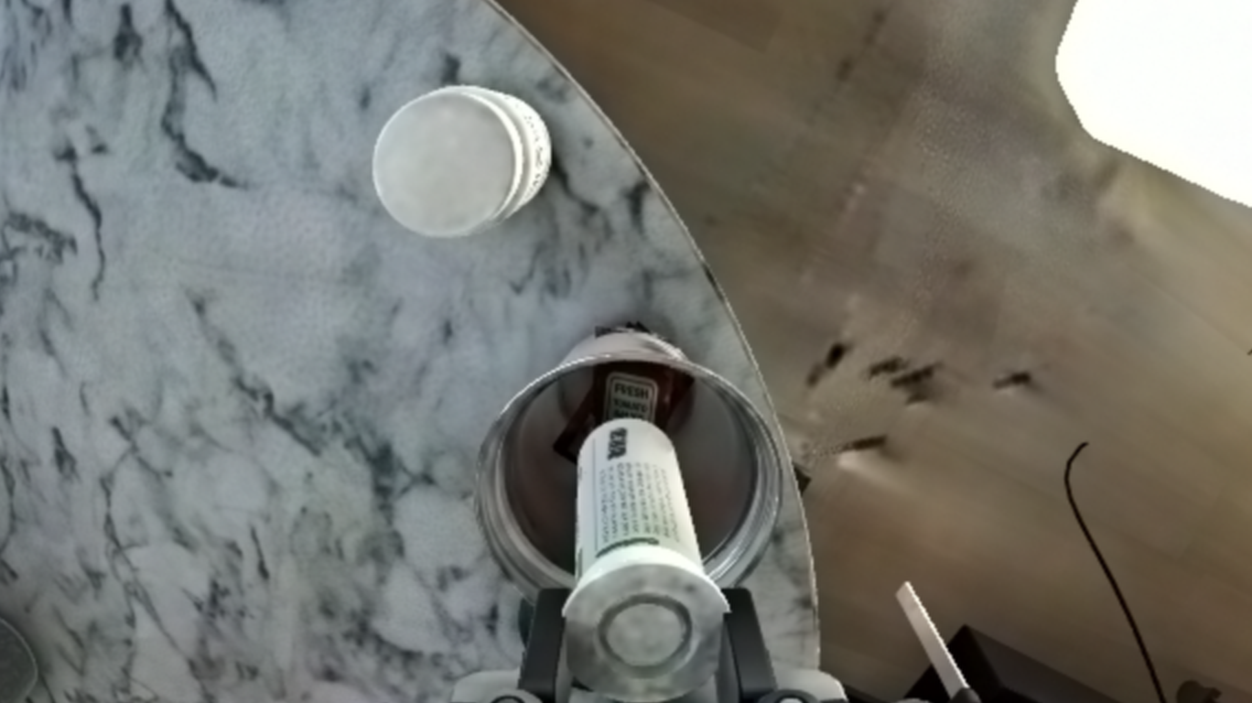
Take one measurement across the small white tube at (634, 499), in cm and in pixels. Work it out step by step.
Actual span ≈ 2.6 cm
Edge pixels: (577, 505), (685, 494)
Span in the image = √((685 - 577)² + (505 - 494)²) = 109 px
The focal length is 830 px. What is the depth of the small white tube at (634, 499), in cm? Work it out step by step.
Depth = focal length · actual span / span in the image = 830 · 2.6 / 109 = 19.8 cm
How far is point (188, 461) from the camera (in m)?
0.38
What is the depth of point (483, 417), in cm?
37.5
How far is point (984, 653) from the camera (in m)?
1.05
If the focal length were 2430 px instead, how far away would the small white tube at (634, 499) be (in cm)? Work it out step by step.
Depth = focal length · actual span / span in the image = 2430 · 2.6 / 109 = 58.0 cm
